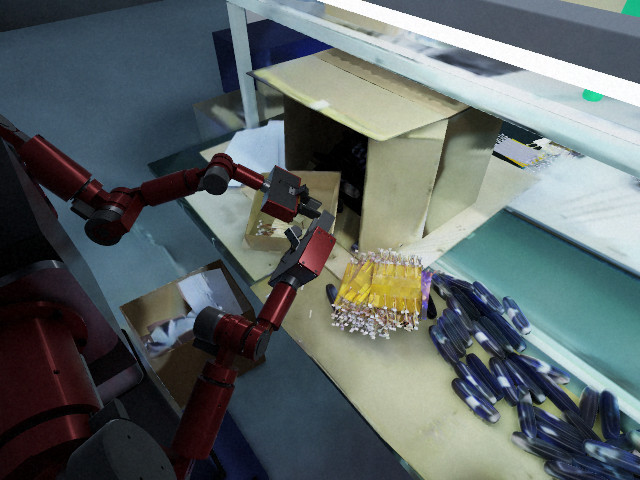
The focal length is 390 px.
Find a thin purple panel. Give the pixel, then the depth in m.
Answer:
(426,277), 0.962 m

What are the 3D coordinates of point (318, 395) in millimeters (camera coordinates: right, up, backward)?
(-6, -628, -1565)

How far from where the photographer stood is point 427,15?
48.4cm

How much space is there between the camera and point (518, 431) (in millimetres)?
765

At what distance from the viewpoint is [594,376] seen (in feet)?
2.79

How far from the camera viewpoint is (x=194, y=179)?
3.041 ft

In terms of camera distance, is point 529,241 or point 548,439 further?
point 529,241

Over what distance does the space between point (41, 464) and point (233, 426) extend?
123.1 cm

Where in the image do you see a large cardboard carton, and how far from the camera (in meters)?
[308,72], 1.045 meters

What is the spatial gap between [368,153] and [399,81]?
0.28 metres

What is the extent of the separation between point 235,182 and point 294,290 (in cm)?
73.2

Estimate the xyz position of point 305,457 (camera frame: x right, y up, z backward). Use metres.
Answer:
(-0.053, -0.789, -1.406)

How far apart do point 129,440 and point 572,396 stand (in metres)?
0.85

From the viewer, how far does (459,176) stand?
106.0cm

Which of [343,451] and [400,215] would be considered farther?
[343,451]

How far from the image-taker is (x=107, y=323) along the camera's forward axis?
0.53 metres

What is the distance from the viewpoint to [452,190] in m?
1.08

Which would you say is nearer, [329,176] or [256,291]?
[256,291]

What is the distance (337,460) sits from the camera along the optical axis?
4.586ft
